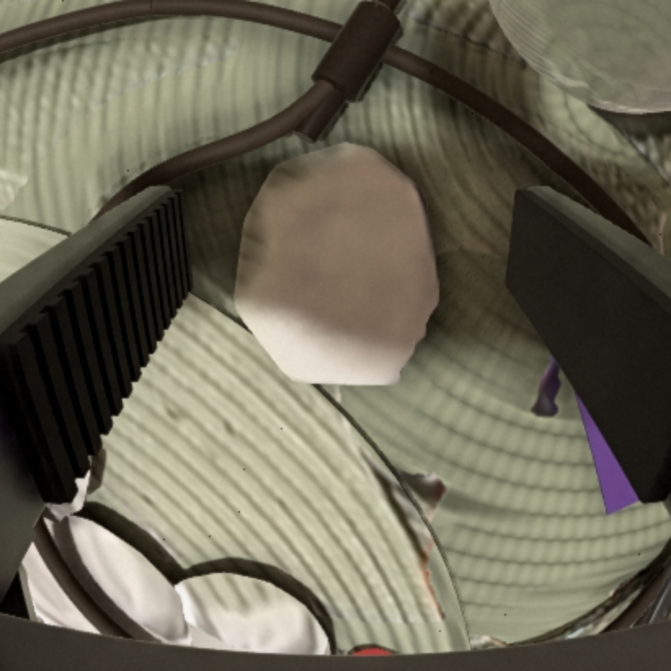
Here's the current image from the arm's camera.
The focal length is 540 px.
1. how far away is the white fabric circle located at (297, 286) from the camera in this shot
Measure in mm.
121 mm
2. distance from camera to the dark brown cable located at (340, 82) (mm)?
110 mm
3. Guess how far the spot at pixel (294, 88) is from the lens. Measure in mm.
123 mm
4. What distance is there between the dark brown cable located at (340, 82) and the white fabric circle located at (297, 286) (mm)?
47 mm
